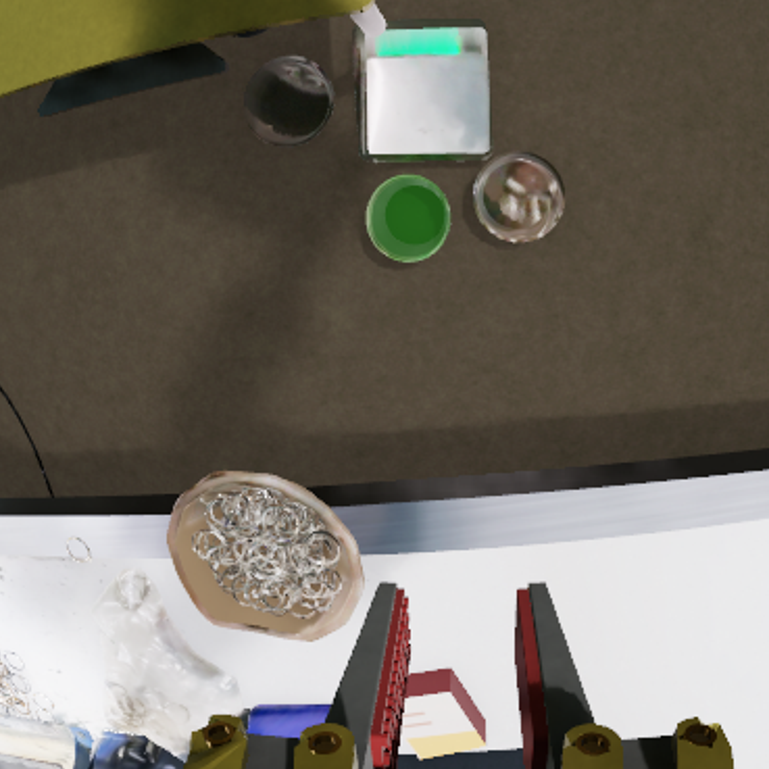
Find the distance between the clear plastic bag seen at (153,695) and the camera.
16.4 in.
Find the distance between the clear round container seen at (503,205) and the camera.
27.4 in.
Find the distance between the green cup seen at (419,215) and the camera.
27.5 in.
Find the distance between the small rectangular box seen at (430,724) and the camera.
15.8 in.
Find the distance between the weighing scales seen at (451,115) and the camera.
24.5 in.
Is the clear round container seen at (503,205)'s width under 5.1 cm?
No.
